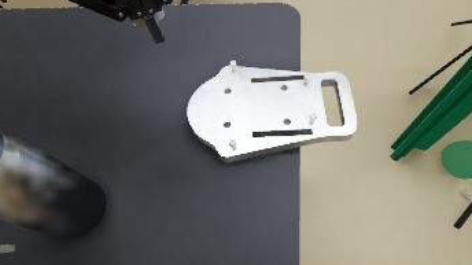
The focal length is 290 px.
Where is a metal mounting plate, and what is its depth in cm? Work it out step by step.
Location: (253, 127)
Endpoints: (188, 119), (351, 89)
Span in pixels = sqrt((351 - 188)**2 + (119 - 89)**2) = 166 px
Physical span ~ 28.2 cm
Depth = focal length * physical span / span in pixels = 290 * 28.2 / 166 = 49.3 cm
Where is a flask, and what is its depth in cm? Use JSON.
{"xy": [11, 169], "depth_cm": 29.6}
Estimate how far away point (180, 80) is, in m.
0.56
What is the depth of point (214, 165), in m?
0.47
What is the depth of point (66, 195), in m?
0.37
